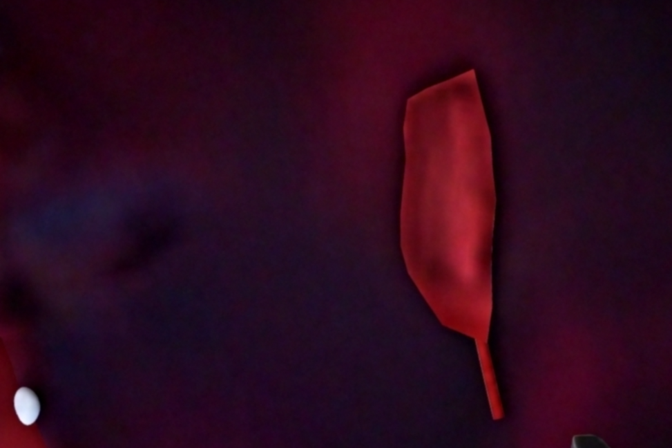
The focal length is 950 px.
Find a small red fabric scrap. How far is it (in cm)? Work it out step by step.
Position in the image: (462, 140)
Endpoints: (401, 247), (492, 244)
Span in pixels = sqrt((492 - 401)^2 + (247 - 244)^2) = 91 px
Actual span: about 1.6 cm
Depth = focal length * actual span / span in pixels = 950 * 1.6 / 91 = 16.7 cm
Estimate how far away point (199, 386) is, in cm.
16.9
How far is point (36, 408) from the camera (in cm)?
17.0
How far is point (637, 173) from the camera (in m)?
0.16
